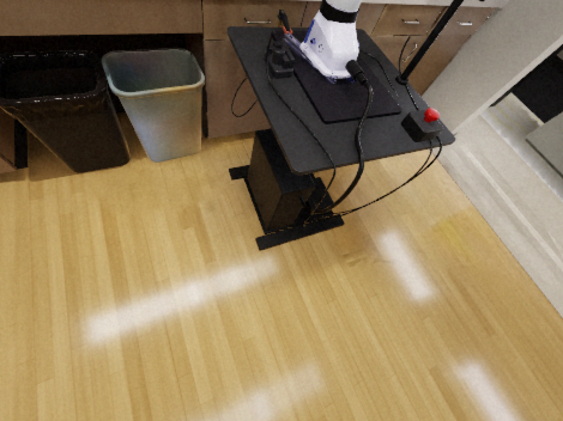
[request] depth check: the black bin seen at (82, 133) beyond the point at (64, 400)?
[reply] Yes.
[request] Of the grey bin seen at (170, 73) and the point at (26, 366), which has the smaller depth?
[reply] The point at (26, 366).
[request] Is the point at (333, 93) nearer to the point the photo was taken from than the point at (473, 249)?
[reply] Yes.
